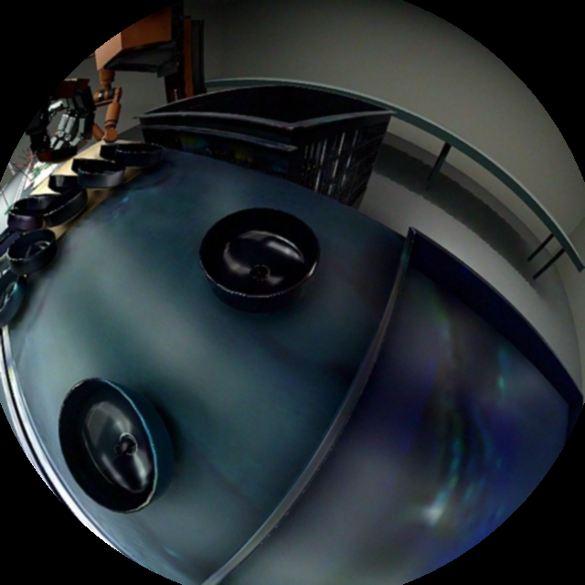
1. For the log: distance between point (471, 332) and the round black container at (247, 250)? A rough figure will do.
Around 8 inches, point to point.
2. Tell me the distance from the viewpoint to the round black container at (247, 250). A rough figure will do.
I'd estimate 6 inches.
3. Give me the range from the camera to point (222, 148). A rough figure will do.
That's 10 inches.
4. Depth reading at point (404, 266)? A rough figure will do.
That's 5 inches.
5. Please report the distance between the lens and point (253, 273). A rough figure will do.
Close to 6 inches.
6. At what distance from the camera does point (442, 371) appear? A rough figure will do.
About 5 inches.
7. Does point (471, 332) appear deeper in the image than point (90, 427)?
yes
